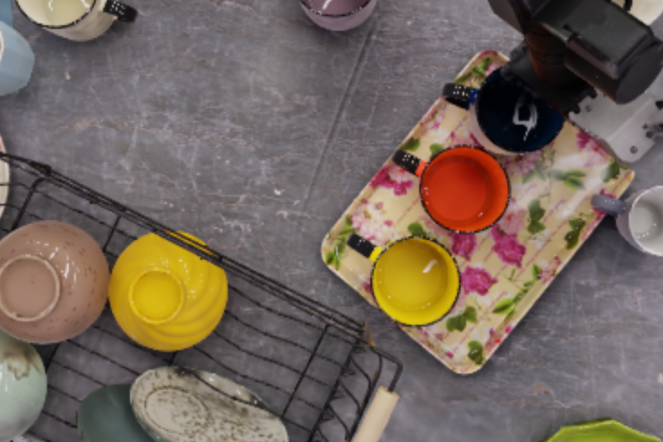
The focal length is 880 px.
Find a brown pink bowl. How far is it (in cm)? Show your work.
Position in the image: (60, 275)
Edge pixels: (18, 229), (73, 337)
Size in the image = √((73 − 18)² + (337 − 229)²) = 121 px
Physical size ≈ 12.4 cm
Distance = focal length × physical size / size in the image = 880 × 12.4 / 121 = 90.2 cm
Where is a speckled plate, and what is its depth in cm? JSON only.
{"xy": [186, 417], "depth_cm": 88.8}
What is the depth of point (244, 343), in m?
0.953
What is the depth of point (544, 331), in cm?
94.2
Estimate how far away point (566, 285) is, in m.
0.945
